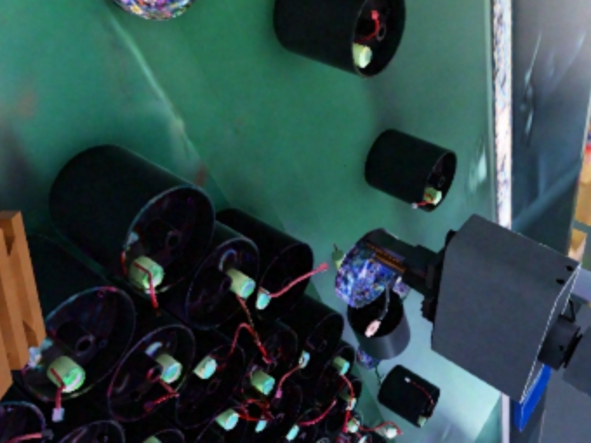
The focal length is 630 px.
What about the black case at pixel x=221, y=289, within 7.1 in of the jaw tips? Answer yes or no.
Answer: No.
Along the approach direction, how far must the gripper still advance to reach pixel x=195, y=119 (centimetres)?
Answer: About 40.9 cm along the axis.
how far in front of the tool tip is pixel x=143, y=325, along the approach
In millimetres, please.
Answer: 288 mm along the approach axis.
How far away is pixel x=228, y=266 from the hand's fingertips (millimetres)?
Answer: 424 mm from the fingertips.
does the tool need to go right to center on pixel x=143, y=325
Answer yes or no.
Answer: No.
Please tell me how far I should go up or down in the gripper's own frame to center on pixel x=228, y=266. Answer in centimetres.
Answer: You'd move 20.4 cm down.
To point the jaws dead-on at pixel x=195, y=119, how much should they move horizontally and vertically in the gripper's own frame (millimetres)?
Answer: You'd move 112 mm left and 100 mm down.
